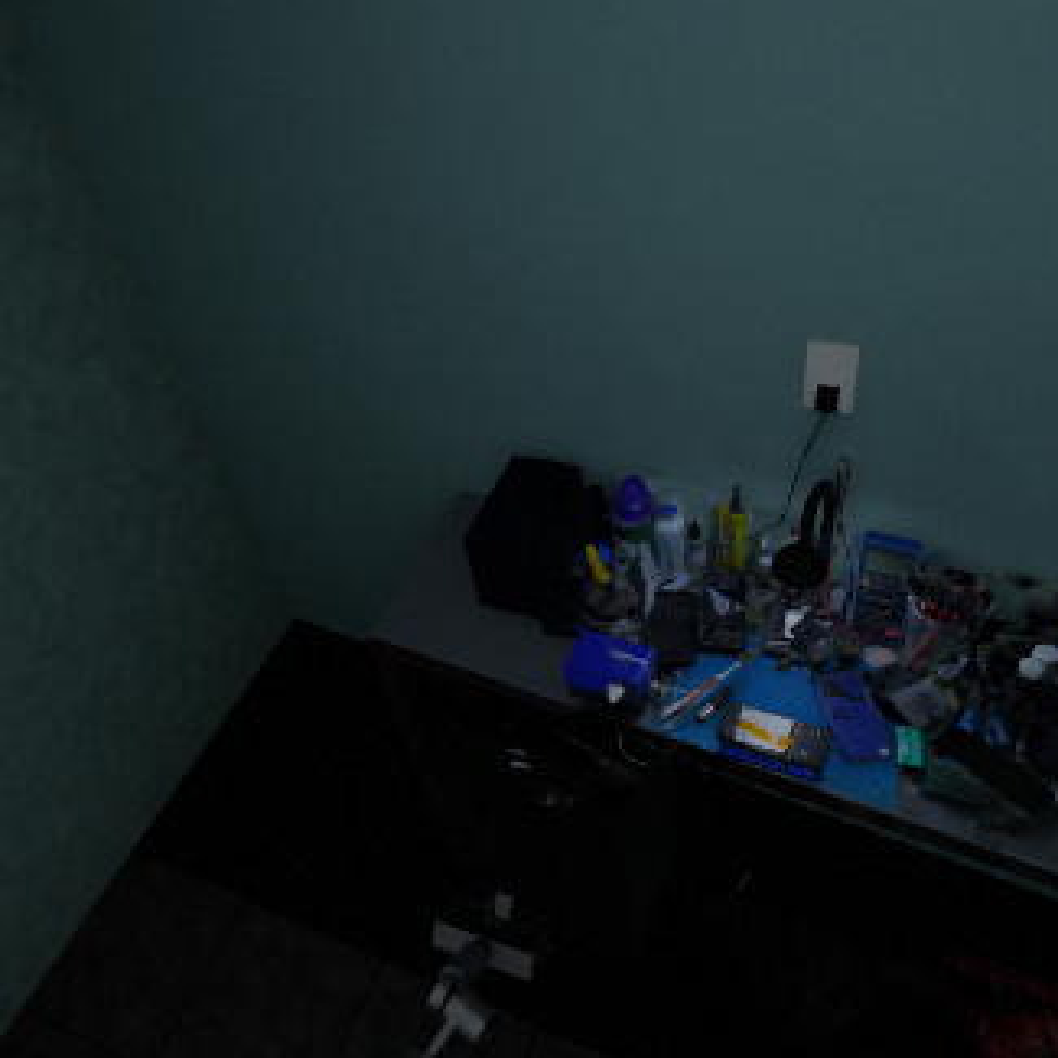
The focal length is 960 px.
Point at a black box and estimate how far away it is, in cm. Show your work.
Location: (522, 568)
Endpoints: (491, 605), (563, 462)
Span in the image = sqrt((563 - 491)**2 + (605 - 462)**2) = 160 px
Real span ~ 29.7 cm
Depth = focal length * real span / span in the image = 960 * 29.7 / 160 = 178.2 cm
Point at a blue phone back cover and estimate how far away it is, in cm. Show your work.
Location: (835, 685)
Endpoints: (830, 667), (872, 761)
Span in the image = sqrt((872 - 830)**2 + (761 - 667)**2) = 103 px
Real span ~ 17.0 cm
Depth = focal length * real span / span in the image = 960 * 17.0 / 103 = 158.4 cm
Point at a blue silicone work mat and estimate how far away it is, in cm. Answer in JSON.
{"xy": [760, 695], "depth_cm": 156.2}
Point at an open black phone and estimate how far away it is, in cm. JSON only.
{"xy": [740, 734], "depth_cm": 150.7}
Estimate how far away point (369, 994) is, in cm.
208.4
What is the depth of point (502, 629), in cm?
175.5
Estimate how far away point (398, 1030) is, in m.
2.021
